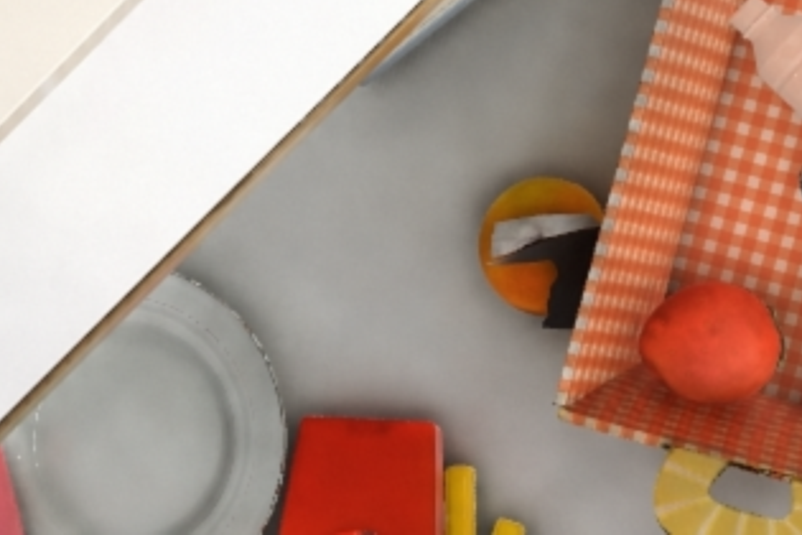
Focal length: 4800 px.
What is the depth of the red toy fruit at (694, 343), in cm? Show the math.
True span: about 6.1 cm
Edge pixels: (639, 343), (783, 343)
Apparent span = 783 - 639 = 144 px
Depth = focal length * true span / apparent span = 4800 * 6.1 / 144 = 203.3 cm
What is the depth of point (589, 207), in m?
2.078
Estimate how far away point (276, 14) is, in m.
1.605
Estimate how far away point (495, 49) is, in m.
2.116
